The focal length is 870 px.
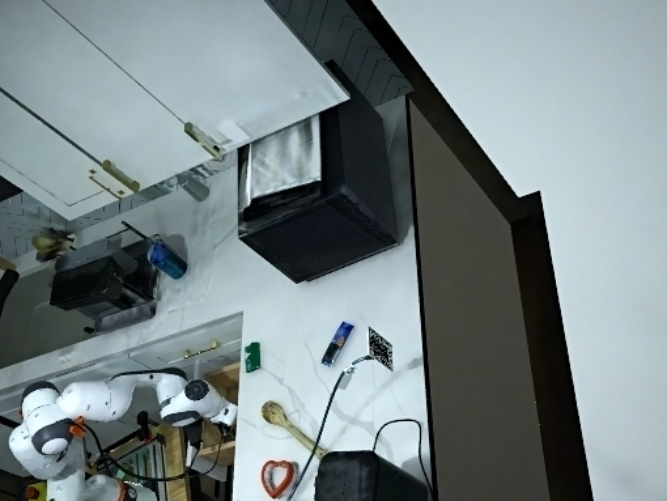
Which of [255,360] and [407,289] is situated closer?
[407,289]

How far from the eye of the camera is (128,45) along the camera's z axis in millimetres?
2324

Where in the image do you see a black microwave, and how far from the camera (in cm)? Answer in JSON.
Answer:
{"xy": [352, 211], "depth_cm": 246.6}

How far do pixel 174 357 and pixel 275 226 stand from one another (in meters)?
0.919

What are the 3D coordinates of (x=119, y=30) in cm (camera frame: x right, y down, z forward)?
(-55.9, -57.4, 228.2)

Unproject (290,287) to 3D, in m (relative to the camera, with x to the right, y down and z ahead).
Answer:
(-0.136, 0.117, 2.789)

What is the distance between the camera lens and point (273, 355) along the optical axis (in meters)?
2.689

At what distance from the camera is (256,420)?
260.2 cm

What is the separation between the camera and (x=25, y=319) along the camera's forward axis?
12.706 ft

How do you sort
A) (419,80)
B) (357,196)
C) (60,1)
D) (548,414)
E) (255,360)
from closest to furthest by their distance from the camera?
1. (60,1)
2. (357,196)
3. (255,360)
4. (419,80)
5. (548,414)

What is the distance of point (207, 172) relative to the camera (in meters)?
3.278

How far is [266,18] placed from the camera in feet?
7.389

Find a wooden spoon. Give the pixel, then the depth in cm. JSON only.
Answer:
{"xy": [307, 442], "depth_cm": 245.1}

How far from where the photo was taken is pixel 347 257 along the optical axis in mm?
2648

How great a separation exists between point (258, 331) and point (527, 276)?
1199mm

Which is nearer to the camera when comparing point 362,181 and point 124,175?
point 362,181

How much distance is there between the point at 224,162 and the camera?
3232mm

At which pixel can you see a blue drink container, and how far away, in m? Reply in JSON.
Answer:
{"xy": [157, 251], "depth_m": 3.030}

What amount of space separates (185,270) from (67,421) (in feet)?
2.833

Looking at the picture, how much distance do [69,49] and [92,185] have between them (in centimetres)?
59.3
